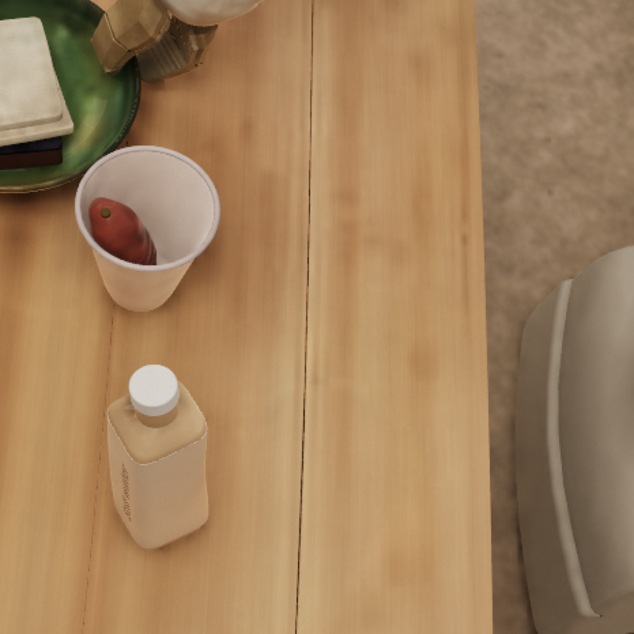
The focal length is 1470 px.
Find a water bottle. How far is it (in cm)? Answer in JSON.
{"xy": [153, 517], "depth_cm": 101.6}
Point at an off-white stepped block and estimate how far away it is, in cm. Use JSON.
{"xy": [18, 89], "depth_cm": 114.8}
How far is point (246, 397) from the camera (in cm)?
113.8
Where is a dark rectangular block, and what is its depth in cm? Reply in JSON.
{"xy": [41, 148], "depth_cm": 115.2}
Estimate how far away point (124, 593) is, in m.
1.056
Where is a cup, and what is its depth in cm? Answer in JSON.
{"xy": [159, 199], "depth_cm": 112.2}
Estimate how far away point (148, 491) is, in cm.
97.6
